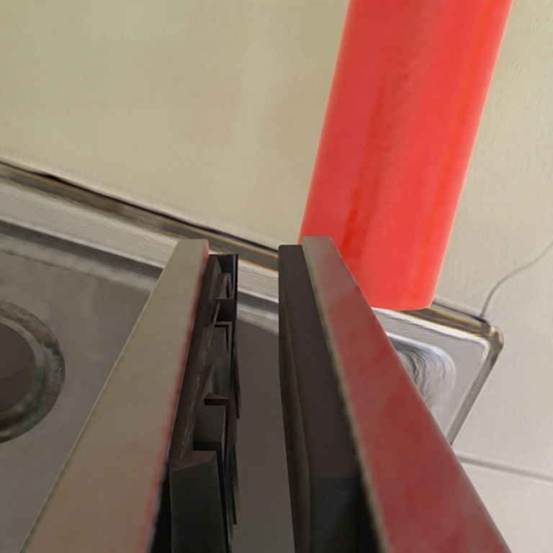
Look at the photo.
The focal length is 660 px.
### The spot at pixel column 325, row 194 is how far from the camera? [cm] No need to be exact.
About 13 centimetres.

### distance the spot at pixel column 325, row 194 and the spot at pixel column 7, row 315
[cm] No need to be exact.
About 35 centimetres.

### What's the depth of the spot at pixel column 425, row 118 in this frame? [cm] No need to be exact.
About 12 centimetres.

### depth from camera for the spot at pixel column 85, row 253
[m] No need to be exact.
About 0.23 metres.

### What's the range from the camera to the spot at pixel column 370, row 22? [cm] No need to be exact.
About 12 centimetres.

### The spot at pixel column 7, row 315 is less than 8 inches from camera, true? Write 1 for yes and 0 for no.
0

